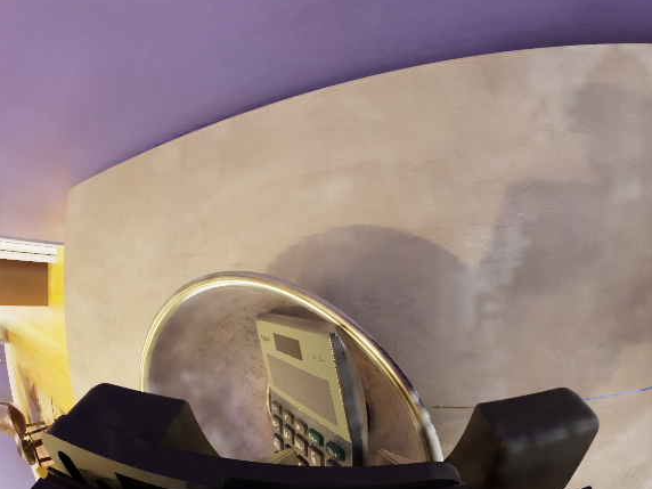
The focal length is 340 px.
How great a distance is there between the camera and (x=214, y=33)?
17.8 centimetres

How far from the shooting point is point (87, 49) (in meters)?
0.163

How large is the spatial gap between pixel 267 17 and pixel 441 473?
0.723 ft

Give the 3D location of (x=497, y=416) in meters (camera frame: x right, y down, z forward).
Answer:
(0.025, 0.026, 0.041)

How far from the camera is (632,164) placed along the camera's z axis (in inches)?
5.29

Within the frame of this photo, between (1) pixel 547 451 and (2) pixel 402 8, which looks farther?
(2) pixel 402 8

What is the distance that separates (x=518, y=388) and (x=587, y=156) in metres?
0.141

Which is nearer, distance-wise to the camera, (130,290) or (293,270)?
(293,270)

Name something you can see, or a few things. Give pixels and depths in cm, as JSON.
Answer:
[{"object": "grey calculator", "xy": [327, 433], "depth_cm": 14.1}]

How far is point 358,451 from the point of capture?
12.3cm

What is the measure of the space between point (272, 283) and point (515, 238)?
0.437ft

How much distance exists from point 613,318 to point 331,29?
0.811ft

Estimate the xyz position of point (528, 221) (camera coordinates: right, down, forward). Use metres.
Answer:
(0.114, -0.011, 0.165)

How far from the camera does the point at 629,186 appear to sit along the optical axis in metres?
0.135

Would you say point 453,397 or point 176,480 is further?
point 453,397

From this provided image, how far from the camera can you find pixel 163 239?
304 mm

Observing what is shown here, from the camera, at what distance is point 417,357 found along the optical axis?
0.189 m

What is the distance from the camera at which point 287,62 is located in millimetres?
219
